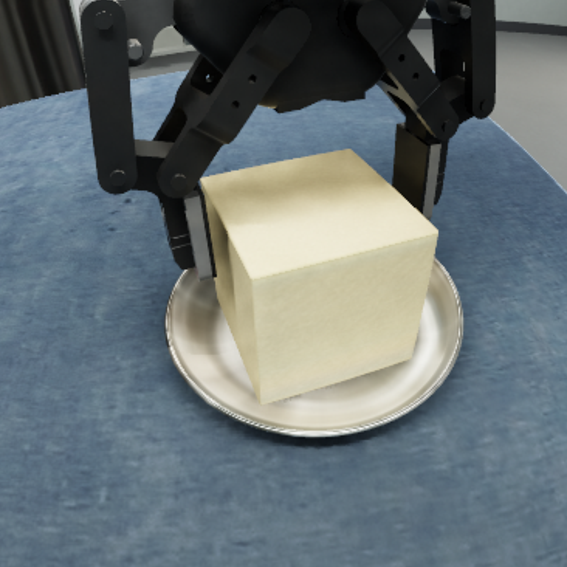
which is deeper the yellow cube @ column 333, row 281 or the metal plate @ column 213, row 361
the metal plate
Tell me how far it is between the surface at column 254, row 326 and the metal plate @ column 213, row 361. Give it in cm.
5.7 centimetres
Need the farther of the surface at column 292, row 411 and the surface at column 432, row 498 from the camera.
the surface at column 292, row 411
Which is closer: the surface at column 51, row 290, the surface at column 254, row 326?
the surface at column 254, row 326
What's the distance to the surface at column 225, row 216 from the camera position (cm)?
18.2 centimetres
The surface at column 409, row 89 — depth (cm)?
15.5 centimetres
Find the distance between the surface at column 546, row 454 and the camera. Give it in cm.
18.1 centimetres
